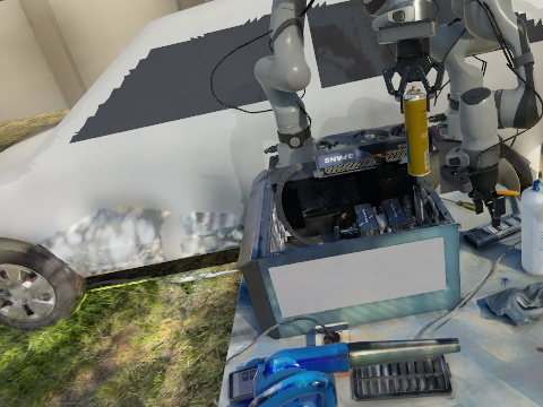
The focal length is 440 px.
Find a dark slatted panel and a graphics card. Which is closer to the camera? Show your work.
Dark slatted panel: at (406, 393), depth ~ 83.6 cm
Graphics card: at (391, 141), depth ~ 119.2 cm
Depths: 83.6 < 119.2
Answer: dark slatted panel
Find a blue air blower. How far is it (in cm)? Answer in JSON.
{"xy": [279, 371], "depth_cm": 76.5}
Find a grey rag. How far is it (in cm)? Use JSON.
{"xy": [527, 297], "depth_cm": 96.4}
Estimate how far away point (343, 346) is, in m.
0.79
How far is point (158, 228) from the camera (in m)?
2.17
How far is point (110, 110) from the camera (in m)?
1.95
